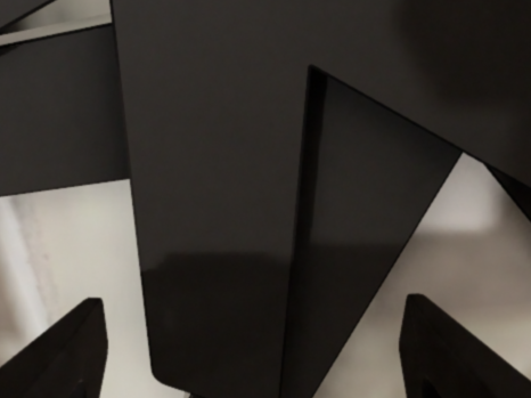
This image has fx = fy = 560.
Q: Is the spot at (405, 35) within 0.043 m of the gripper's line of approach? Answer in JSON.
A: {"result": false}
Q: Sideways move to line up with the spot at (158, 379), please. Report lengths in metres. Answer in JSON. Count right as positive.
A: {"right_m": -0.022}
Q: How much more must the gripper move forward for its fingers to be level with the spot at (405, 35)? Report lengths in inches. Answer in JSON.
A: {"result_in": 0.4}
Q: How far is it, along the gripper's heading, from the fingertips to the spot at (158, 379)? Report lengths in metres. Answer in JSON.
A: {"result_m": 0.009}
